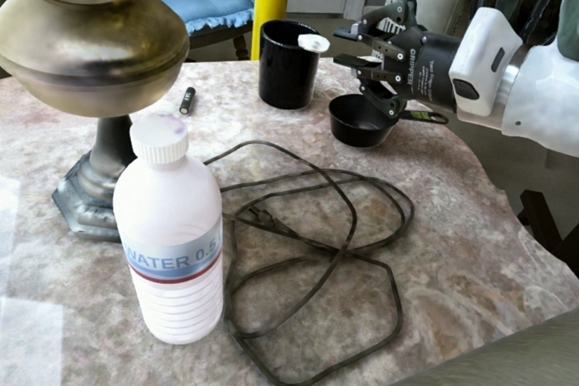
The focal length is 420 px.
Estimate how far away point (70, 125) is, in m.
0.50
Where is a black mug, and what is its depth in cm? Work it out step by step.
Position in the image: (287, 66)
Edge pixels: (284, 109), (291, 21)
Apparent span = sqrt((291 - 284)**2 + (109 - 21)**2) = 88 px
Actual span ~ 12.2 cm
Distance = focal length * actual span / apparent span = 420 * 12.2 / 88 = 58.2 cm
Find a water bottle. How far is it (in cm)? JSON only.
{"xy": [167, 254], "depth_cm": 25.1}
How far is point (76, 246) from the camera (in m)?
0.39
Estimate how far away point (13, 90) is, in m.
0.53
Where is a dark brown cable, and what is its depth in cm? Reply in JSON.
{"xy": [264, 213], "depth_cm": 43.8}
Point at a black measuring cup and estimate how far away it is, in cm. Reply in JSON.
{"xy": [372, 123], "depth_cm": 60.1}
